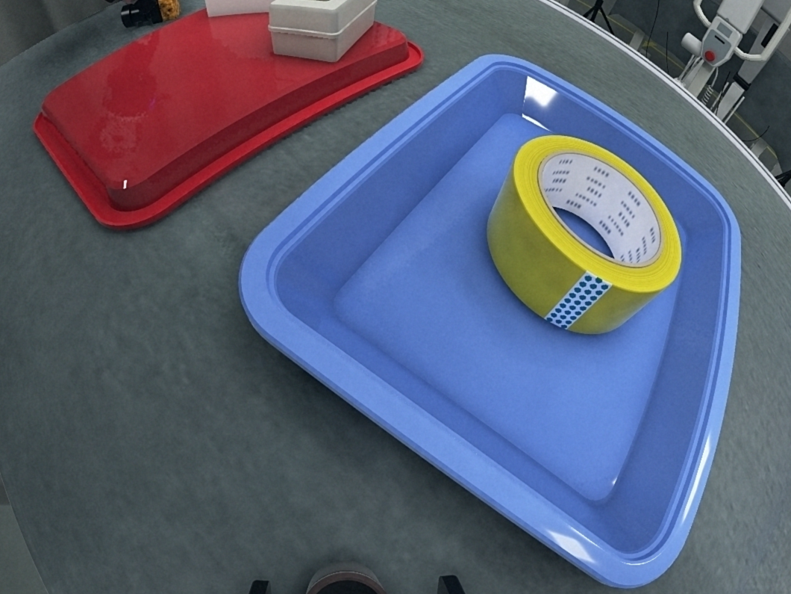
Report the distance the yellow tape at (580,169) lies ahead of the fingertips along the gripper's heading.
0.072 m

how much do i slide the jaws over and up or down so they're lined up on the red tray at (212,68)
left by 0.106 m / up by 0.313 m

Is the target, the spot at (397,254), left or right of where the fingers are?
right

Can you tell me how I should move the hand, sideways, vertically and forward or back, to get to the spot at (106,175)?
left by 0.156 m / up by 0.202 m / forward by 0.092 m

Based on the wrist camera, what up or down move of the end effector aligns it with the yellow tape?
up by 0.199 m

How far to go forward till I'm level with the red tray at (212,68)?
0.142 m

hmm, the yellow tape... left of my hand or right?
right

